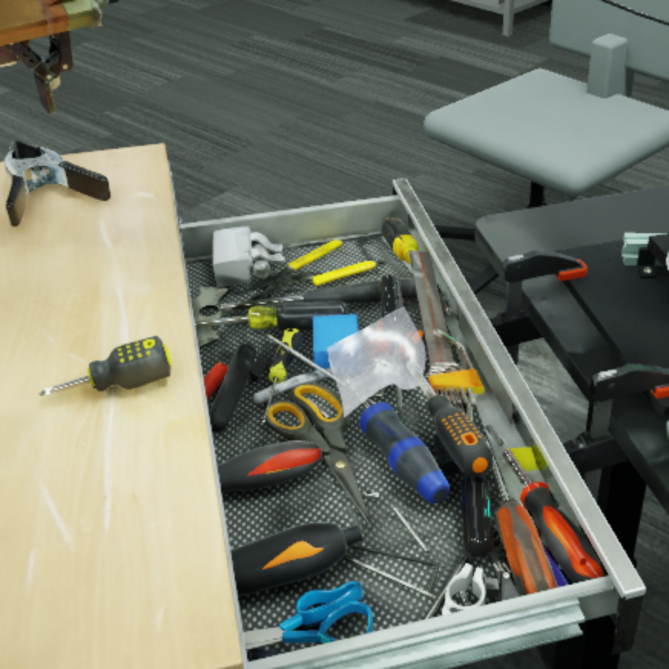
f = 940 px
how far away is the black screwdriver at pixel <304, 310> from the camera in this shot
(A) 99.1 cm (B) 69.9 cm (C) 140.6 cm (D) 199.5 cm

A

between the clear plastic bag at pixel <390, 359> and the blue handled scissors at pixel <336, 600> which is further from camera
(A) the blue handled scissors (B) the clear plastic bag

B

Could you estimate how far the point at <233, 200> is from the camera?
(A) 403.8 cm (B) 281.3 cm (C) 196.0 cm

B

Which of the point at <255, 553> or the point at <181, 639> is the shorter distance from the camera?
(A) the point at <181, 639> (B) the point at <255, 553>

A

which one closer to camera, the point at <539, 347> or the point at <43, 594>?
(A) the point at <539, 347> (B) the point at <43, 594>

B

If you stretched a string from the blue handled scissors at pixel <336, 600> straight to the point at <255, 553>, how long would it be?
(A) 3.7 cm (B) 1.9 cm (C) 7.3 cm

C

